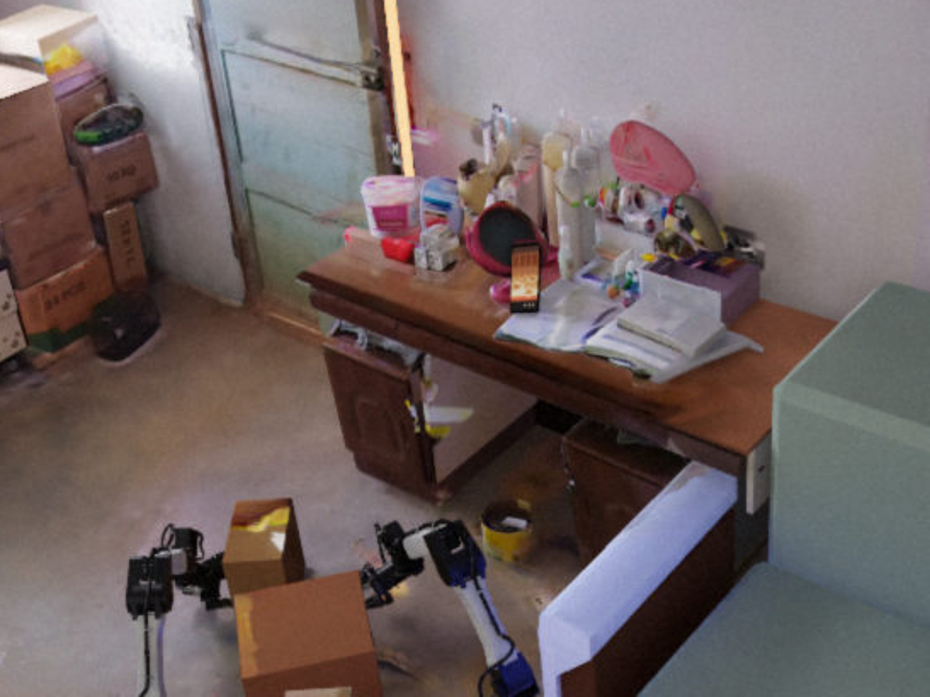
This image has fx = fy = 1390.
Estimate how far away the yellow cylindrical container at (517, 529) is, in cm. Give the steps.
Physical span ≈ 17.0 cm
Edges: (509, 498), (509, 562)
Span in pixels = 562 - 498 = 64 px
Distance = focal length · physical span / span in pixels = 1390 · 17.0 / 64 = 369.2 cm
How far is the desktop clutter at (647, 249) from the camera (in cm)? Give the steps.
Physical span ≈ 46.3 cm
Edges: (559, 233), (759, 270)
Span in pixels = √((759 - 559)² + (270 - 233)²) = 203 px
Distance = focal length · physical span / span in pixels = 1390 · 46.3 / 203 = 317.0 cm
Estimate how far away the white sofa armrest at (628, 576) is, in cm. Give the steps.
Physical span ≈ 12.0 cm
Edges: (601, 552), (649, 595)
Span in pixels = √((649 - 601)² + (595 - 552)²) = 64 px
Distance = focal length · physical span / span in pixels = 1390 · 12.0 / 64 = 260.6 cm
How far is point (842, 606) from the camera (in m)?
2.738
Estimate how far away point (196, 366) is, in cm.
448.5
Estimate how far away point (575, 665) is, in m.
2.615
